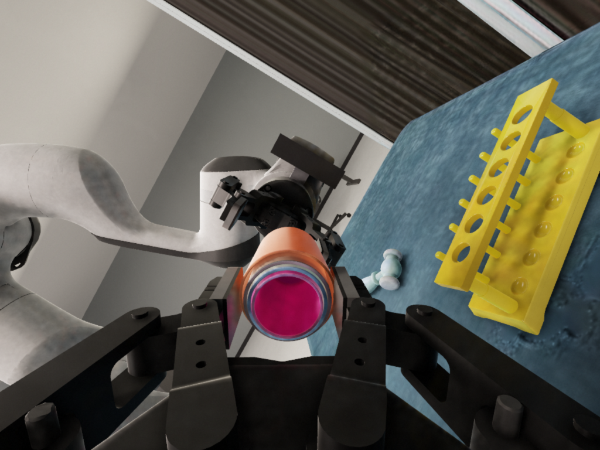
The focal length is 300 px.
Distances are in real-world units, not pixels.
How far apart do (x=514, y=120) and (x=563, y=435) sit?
34.9cm

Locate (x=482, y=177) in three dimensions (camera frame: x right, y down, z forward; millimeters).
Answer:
(191, -49, 315)

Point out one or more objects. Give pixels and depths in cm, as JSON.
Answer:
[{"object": "toy hammer", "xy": [370, 282], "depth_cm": 58.6}, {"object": "yellow test tube rack", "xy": [560, 160], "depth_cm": 32.8}]

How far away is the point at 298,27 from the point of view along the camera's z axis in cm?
96.0

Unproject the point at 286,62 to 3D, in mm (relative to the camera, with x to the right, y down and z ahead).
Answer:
(-46, -542, 1007)

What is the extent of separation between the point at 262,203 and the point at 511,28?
0.57 meters

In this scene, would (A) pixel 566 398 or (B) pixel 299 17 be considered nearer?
(A) pixel 566 398

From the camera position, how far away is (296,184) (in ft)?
1.14

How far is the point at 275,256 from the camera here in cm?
14.0

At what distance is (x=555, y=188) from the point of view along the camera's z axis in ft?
1.04

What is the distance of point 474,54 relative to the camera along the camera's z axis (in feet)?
3.13

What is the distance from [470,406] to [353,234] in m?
0.84

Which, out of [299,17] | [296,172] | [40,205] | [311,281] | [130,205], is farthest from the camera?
[299,17]

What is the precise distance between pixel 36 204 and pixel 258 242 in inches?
12.32

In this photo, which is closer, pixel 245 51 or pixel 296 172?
pixel 296 172

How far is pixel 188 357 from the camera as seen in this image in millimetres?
73

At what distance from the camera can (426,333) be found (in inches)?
3.72

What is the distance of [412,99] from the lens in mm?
1016
